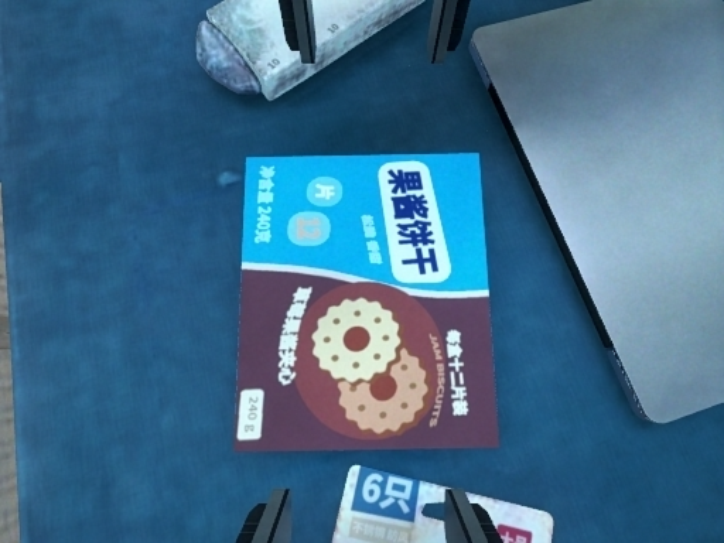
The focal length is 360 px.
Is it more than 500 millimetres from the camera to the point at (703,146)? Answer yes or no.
no
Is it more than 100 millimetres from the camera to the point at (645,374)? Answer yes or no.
yes
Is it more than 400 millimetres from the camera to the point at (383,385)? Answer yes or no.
no
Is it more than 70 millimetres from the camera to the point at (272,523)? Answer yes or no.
yes
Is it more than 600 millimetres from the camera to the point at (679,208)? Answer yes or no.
no
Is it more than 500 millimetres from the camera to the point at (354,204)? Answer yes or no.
no
